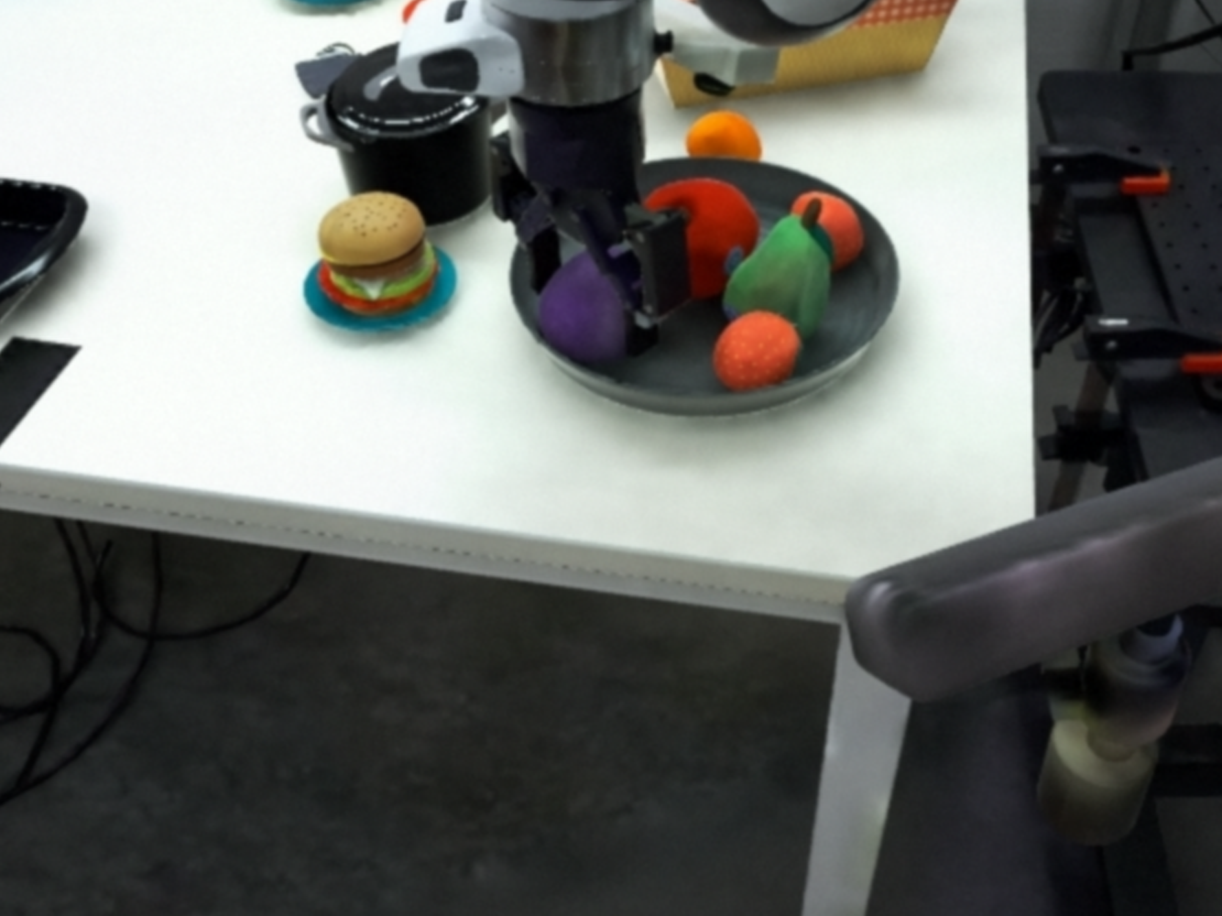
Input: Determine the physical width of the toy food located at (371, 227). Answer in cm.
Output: 6.6 cm
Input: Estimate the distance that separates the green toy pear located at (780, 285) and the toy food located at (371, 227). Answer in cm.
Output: 26.0 cm
